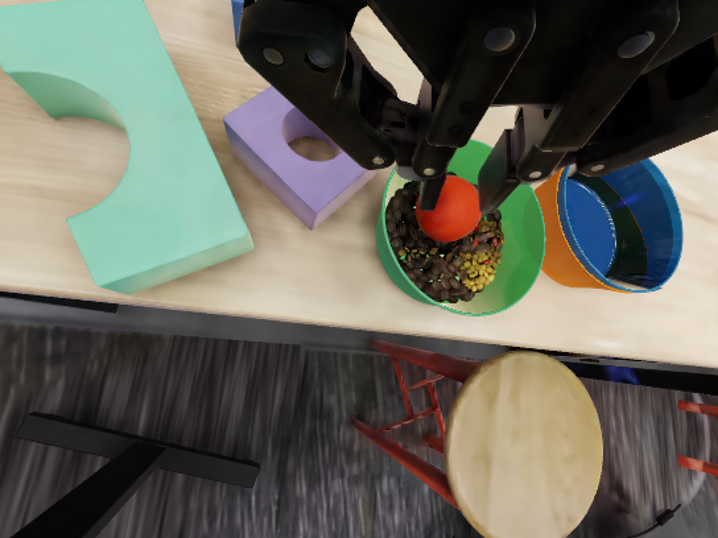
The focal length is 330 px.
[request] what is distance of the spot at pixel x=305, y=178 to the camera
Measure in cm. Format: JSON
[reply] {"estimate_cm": 20.4}
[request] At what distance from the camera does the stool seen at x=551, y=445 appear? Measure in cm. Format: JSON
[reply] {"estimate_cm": 58.8}
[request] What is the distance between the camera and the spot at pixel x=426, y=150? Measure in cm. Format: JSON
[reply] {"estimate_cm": 10.6}
